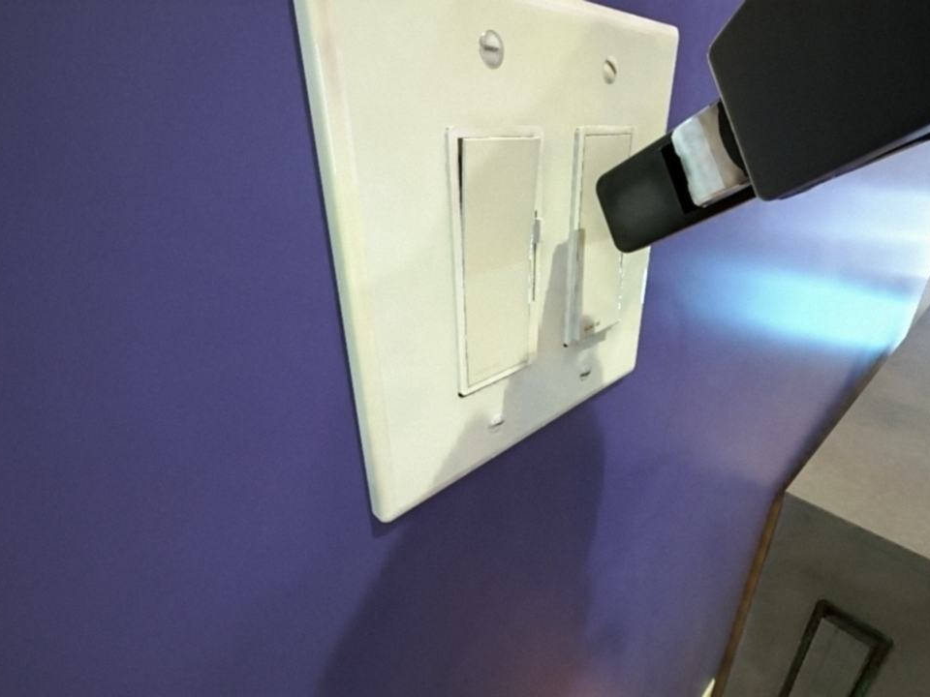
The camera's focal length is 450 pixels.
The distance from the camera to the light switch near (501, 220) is 11.3 cm.
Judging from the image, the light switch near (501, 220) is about 6.2 cm long.
